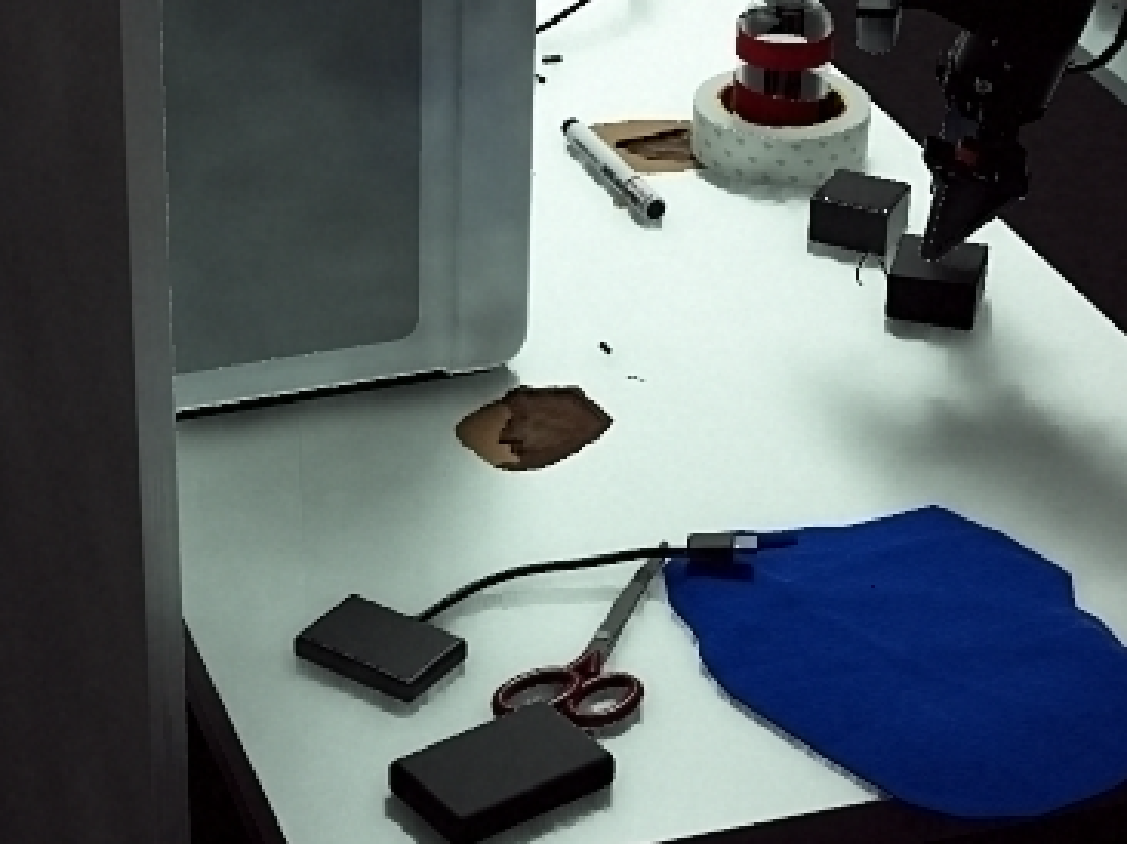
**What is the true length of the black rounded rectangular block at (509, 777), not its size in pixels? I need it in meters. Just the number.**
0.09

